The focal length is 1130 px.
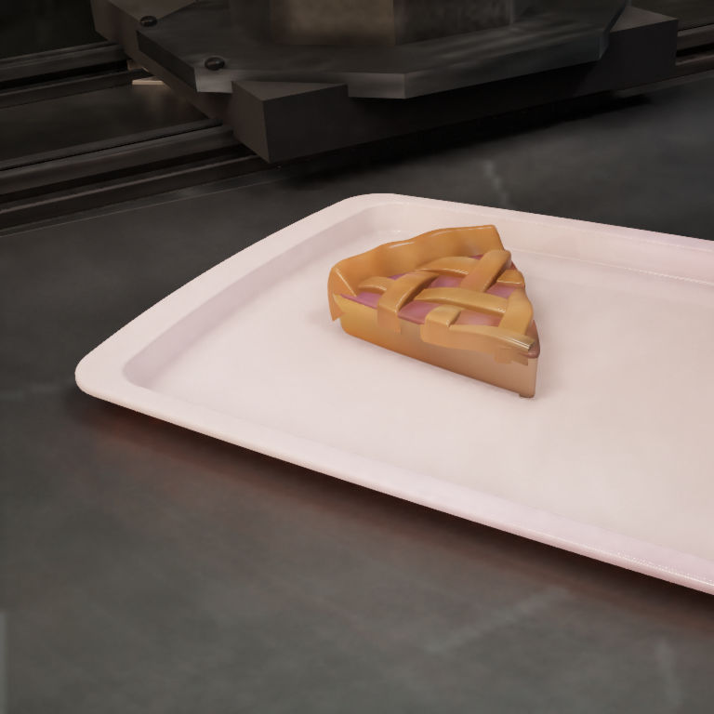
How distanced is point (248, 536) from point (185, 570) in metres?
0.016

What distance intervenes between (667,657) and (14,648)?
0.409 ft

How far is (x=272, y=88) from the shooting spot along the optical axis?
0.417 metres

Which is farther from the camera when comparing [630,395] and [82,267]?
[82,267]

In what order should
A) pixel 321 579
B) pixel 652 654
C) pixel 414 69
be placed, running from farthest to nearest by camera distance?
pixel 414 69 → pixel 321 579 → pixel 652 654

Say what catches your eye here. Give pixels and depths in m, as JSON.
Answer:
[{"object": "pie", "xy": [492, 336], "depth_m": 0.279}]

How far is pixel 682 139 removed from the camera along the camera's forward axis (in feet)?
1.484

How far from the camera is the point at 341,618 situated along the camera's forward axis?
0.222 meters

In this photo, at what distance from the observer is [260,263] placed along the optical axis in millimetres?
346

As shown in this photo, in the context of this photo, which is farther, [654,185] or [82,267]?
[654,185]

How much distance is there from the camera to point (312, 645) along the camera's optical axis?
0.216m

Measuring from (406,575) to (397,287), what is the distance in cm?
9.6

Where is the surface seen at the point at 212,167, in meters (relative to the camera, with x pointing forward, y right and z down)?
(0.448, -0.057, -0.075)

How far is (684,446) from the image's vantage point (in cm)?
26.2

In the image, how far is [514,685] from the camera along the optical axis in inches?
8.02

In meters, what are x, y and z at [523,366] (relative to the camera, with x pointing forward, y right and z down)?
(0.278, 0.041, 0.002)

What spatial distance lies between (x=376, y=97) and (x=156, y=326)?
14.8 centimetres

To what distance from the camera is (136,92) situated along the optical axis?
1.892 feet
